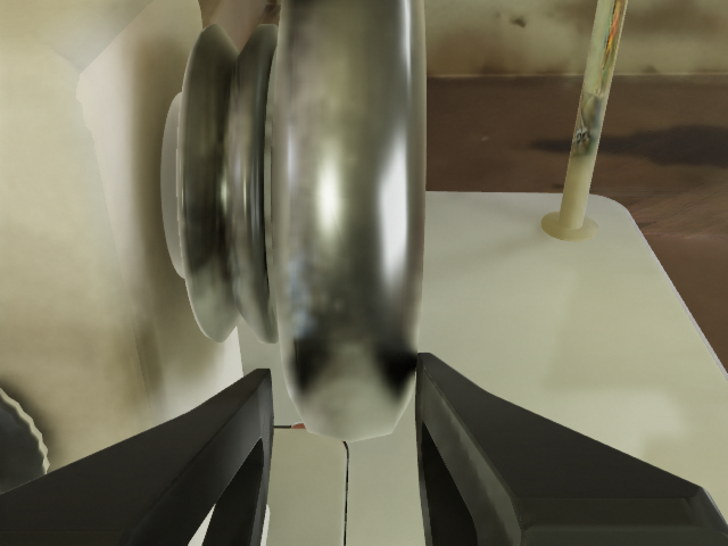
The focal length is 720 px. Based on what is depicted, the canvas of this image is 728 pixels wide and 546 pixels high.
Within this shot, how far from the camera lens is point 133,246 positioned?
0.446 feet

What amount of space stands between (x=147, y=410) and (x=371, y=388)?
0.05m

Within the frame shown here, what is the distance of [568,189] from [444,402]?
1.384ft

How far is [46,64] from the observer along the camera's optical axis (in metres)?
0.12

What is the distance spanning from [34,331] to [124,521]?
3.34 inches

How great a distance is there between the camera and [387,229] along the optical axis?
116 mm

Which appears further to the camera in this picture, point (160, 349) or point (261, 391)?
point (160, 349)

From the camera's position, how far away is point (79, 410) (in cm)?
15.1

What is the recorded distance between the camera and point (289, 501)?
31.6cm

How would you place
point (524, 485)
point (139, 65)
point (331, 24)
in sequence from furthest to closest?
point (139, 65) > point (331, 24) > point (524, 485)

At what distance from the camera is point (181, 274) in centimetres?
16.5

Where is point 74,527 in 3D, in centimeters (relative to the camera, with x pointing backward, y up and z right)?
(-6.5, -2.3, -2.6)

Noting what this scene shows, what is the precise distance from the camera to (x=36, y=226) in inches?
4.98

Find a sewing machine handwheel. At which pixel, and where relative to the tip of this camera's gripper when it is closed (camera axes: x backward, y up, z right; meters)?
[319, 279], offset (0.023, 0.022, -0.004)

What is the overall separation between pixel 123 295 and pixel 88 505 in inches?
2.85

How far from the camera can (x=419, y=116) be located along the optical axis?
0.12m

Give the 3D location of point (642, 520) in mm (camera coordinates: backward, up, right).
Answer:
(-62, -21, 24)

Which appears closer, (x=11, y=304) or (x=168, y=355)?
(x=11, y=304)
